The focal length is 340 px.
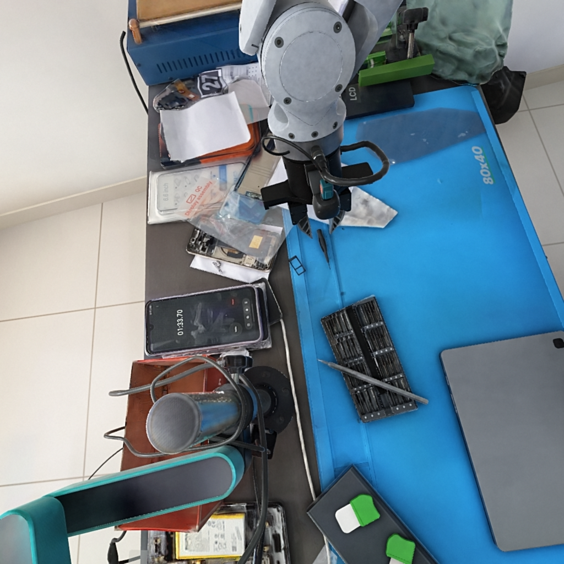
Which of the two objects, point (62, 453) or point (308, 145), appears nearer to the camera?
point (308, 145)

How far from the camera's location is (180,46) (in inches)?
23.68

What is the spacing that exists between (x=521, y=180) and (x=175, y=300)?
1.491 m

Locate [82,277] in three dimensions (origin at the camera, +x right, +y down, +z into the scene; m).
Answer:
(-0.848, -0.020, 1.435)

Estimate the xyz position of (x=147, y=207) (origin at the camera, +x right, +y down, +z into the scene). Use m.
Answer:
(-0.233, -0.129, 0.587)

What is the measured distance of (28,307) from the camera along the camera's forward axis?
1418mm

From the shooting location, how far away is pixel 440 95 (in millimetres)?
592

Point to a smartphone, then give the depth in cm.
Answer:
[222,315], 47.2 cm

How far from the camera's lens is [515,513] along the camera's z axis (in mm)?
395

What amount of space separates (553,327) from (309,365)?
33.7cm

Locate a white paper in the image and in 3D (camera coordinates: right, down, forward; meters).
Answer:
[184,127], at (-0.166, -0.263, 0.575)

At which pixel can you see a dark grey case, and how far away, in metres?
[374, 546], 0.390 metres

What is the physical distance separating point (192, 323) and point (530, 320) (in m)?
0.468

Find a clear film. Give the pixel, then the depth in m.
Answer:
[422,129], 0.570 m

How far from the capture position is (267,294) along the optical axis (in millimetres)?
510

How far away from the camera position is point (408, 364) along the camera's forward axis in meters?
0.466

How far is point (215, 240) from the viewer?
1.797ft

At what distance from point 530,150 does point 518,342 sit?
1345mm

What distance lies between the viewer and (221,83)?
62.2 cm

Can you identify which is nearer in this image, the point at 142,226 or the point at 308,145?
the point at 308,145

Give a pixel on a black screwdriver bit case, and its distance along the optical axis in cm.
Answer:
(346, 335), 46.9 cm

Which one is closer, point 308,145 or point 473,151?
point 308,145
